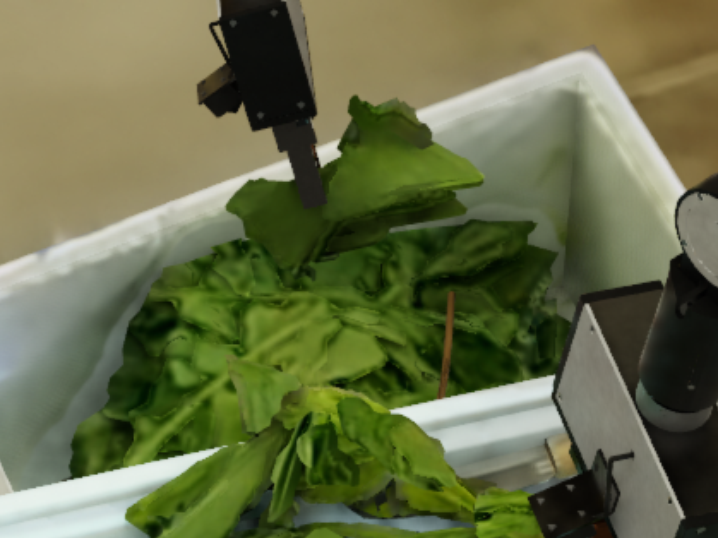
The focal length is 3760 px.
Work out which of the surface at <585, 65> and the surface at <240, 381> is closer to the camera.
surface at <240, 381>
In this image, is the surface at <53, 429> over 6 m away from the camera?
no
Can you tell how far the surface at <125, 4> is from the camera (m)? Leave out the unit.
3.35
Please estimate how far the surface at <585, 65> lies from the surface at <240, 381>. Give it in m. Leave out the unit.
0.96
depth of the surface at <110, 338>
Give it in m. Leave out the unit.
2.93
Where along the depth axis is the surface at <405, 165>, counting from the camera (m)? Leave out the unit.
2.50
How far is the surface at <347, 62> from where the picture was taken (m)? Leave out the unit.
3.31
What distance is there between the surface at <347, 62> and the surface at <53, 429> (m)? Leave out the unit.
0.51
